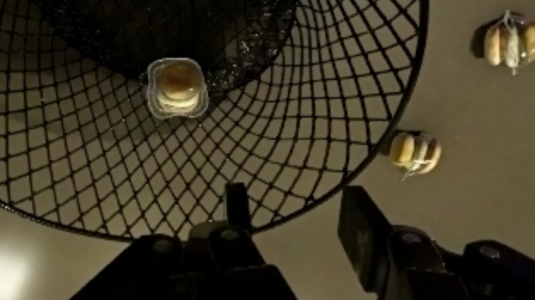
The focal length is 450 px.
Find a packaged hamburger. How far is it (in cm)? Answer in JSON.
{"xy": [428, 149], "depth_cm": 29.9}
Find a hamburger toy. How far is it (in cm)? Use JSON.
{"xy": [166, 87], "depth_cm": 25.0}
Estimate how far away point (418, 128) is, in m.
0.317
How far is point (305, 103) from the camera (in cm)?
29.8
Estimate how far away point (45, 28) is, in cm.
25.7
